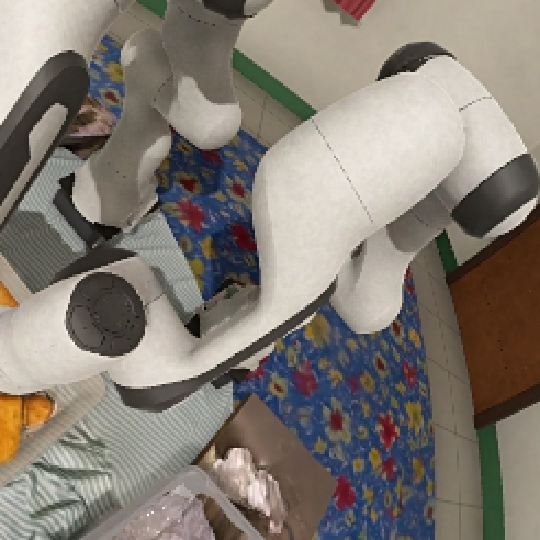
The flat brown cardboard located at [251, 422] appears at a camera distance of 33.2 in.
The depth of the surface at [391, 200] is 11.6 in.
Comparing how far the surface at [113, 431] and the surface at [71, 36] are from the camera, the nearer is the surface at [71, 36].
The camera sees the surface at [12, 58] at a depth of 7.6 in.
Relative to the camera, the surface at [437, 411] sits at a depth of 58.3 in.
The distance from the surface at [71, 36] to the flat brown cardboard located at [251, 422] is 31.6 in.
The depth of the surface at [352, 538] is 35.5 in.
